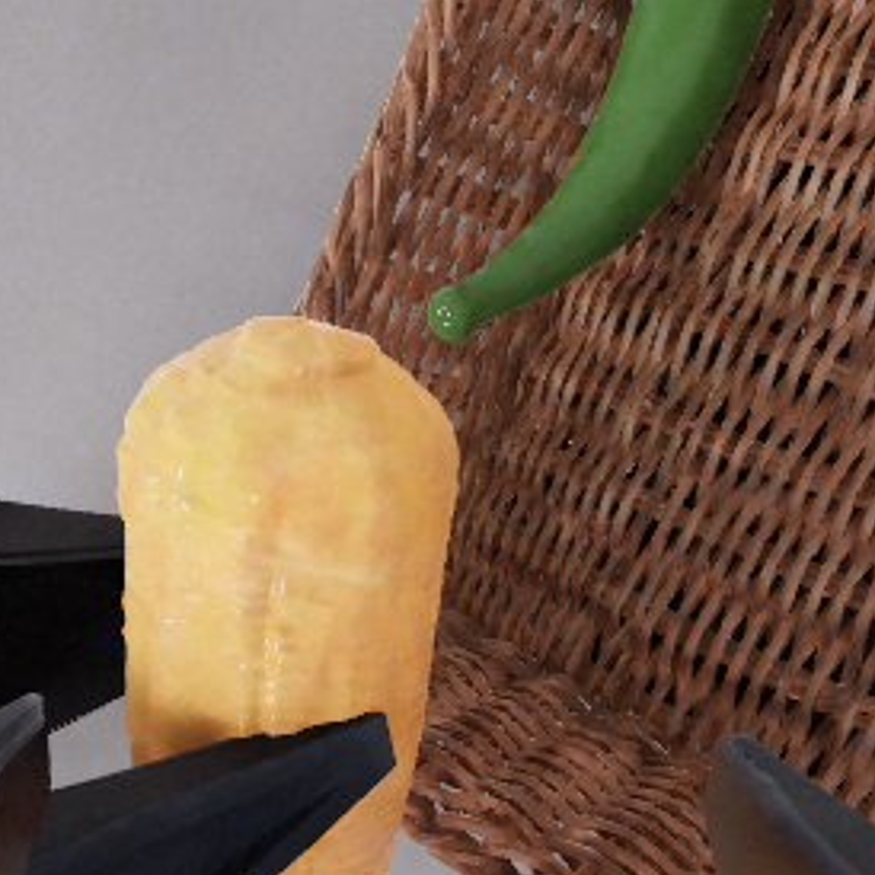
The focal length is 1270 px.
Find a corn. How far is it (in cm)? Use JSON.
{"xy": [336, 493], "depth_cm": 15.6}
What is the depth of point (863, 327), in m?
0.269
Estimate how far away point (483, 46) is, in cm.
30.0
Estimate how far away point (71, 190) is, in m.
0.488
